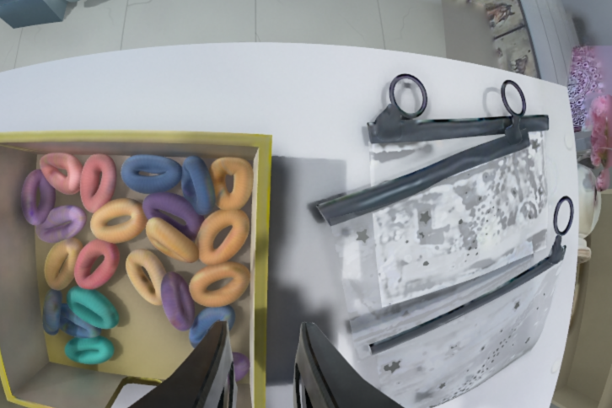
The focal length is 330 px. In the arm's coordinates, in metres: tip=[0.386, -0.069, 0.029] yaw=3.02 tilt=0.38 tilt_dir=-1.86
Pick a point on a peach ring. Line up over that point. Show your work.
Peach ring: at (238, 234)
Spot straight below the gripper: (258, 322)
Error right in the picture ≈ -0.006 m
Error up in the picture ≈ 0.027 m
Picture right, in the arm's axes = (cos(yaw), sin(yaw)) = (cos(3.02), sin(3.02)) = (-0.993, 0.121)
Picture up, in the arm's axes = (-sin(yaw), cos(yaw)) = (-0.121, -0.993)
Move = error right × picture right + error up × picture up = -0.006 × (-0.993, 0.121) + 0.027 × (-0.121, -0.993) = (0.003, -0.028) m
New position = tip + move = (0.386, -0.069) + (0.003, -0.028) = (0.389, -0.097) m
Distance to move = √(0.003² + (-0.028)²) = 0.028 m
Lined up before the move (within 0.02 m)? 0.028 ≥ 0.02, so no
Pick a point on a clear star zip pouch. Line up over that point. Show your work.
Clear star zip pouch: at (428, 357)
Spot straight below the gripper: (258, 322)
Error right in the picture ≈ 0.081 m
Error up in the picture ≈ -0.032 m
Picture right, in the arm's axes = (cos(yaw), sin(yaw)) = (cos(3.02), sin(3.02)) = (-0.993, 0.121)
Picture up, in the arm's axes = (-sin(yaw), cos(yaw)) = (-0.121, -0.993)
Move = error right × picture right + error up × picture up = 0.081 × (-0.993, 0.121) + (-0.032) × (-0.121, -0.993) = (-0.077, 0.042) m
New position = tip + move = (0.386, -0.069) + (-0.077, 0.042) = (0.309, -0.027) m
Distance to move = √((-0.077)² + 0.042²) = 0.088 m
Lined up before the move (within 0.02 m)? 0.088 ≥ 0.02, so no
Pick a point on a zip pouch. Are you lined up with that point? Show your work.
Zip pouch: at (437, 238)
Spot straight below the gripper: (258, 322)
Error right in the picture ≈ 0.086 m
Error up in the picture ≈ 0.025 m
Picture right, in the arm's axes = (cos(yaw), sin(yaw)) = (cos(3.02), sin(3.02)) = (-0.993, 0.121)
Picture up, in the arm's axes = (-sin(yaw), cos(yaw)) = (-0.121, -0.993)
Move = error right × picture right + error up × picture up = 0.086 × (-0.993, 0.121) + 0.025 × (-0.121, -0.993) = (-0.088, -0.014) m
New position = tip + move = (0.386, -0.069) + (-0.088, -0.014) = (0.298, -0.083) m
Distance to move = √((-0.088)² + (-0.014)²) = 0.089 m
Lined up (within 0.02 m)? 0.089 ≥ 0.02, so no
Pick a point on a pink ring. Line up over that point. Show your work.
Pink ring: at (95, 195)
Spot straight below the gripper: (258, 322)
Error right in the picture ≈ -0.071 m
Error up in the picture ≈ 0.042 m
Picture right, in the arm's axes = (cos(yaw), sin(yaw)) = (cos(3.02), sin(3.02)) = (-0.993, 0.121)
Picture up, in the arm's axes = (-sin(yaw), cos(yaw)) = (-0.121, -0.993)
Move = error right × picture right + error up × picture up = -0.071 × (-0.993, 0.121) + 0.042 × (-0.121, -0.993) = (0.065, -0.050) m
New position = tip + move = (0.386, -0.069) + (0.065, -0.050) = (0.451, -0.119) m
Distance to move = √(0.065² + (-0.050)²) = 0.082 m
Lined up before the move (within 0.02 m)? 0.082 ≥ 0.02, so no
